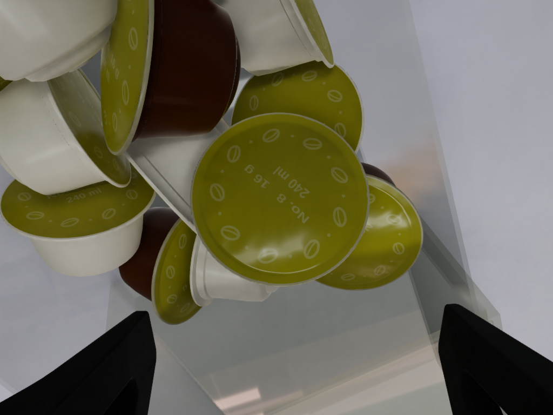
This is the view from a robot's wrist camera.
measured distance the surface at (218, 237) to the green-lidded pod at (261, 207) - 1.6 centimetres
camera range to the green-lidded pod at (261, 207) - 14.9 centimetres
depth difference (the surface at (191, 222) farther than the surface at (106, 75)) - 2.6 centimetres
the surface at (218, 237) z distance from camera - 15.0 centimetres
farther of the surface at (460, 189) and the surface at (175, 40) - The surface at (460, 189)
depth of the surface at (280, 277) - 14.7 centimetres
